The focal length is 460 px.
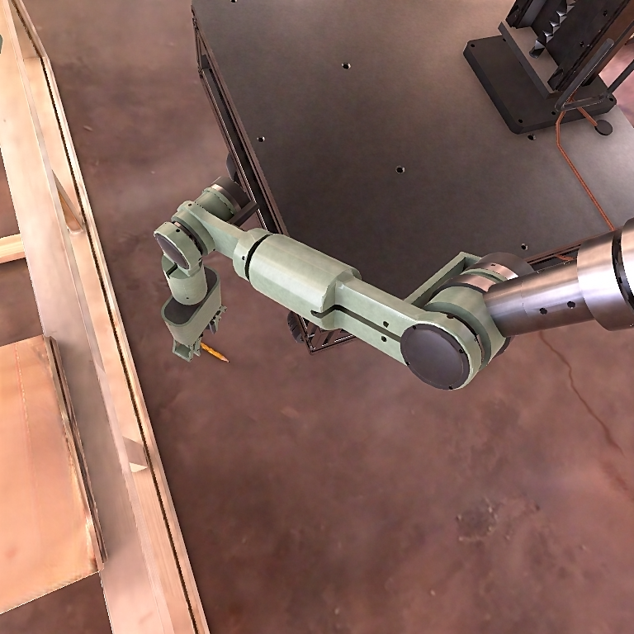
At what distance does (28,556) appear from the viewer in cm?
43.4

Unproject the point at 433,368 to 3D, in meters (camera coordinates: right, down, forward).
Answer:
(0.092, 0.041, 0.366)

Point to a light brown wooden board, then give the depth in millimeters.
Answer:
(81, 456), 493 millimeters

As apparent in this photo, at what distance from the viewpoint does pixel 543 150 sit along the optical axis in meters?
0.67

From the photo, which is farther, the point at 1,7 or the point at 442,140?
the point at 1,7

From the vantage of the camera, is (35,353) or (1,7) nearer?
(35,353)

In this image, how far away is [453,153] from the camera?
2.099 ft

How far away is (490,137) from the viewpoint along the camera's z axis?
0.66 metres

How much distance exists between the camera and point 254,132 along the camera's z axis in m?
0.60

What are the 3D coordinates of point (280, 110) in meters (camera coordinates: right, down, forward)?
(-0.049, -0.278, 0.622)

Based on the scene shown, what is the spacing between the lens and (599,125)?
2.289 ft

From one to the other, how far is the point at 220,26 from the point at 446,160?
373 millimetres

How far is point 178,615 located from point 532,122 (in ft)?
2.90

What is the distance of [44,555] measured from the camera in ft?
1.43

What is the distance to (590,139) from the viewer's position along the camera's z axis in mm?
689

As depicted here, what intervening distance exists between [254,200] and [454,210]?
283 millimetres

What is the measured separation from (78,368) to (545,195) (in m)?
0.64
